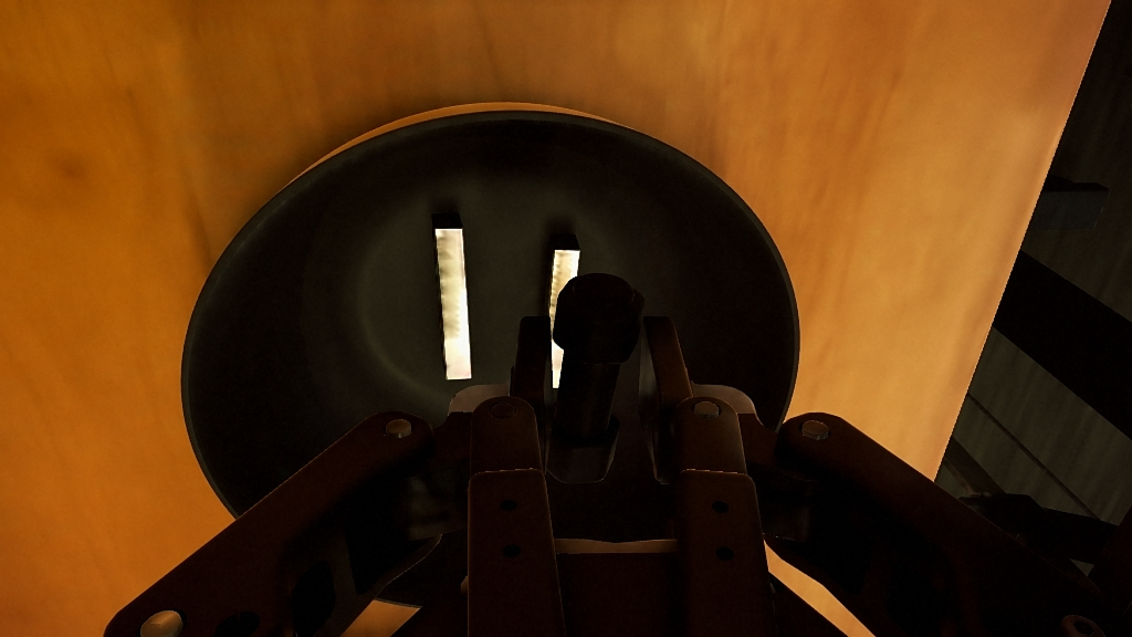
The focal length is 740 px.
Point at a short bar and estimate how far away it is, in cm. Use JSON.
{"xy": [451, 295], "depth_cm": 24.2}
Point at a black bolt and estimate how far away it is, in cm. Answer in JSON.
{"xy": [608, 320], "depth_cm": 16.2}
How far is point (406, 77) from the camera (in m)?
0.221
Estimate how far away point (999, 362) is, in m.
1.369
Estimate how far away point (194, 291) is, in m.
0.243
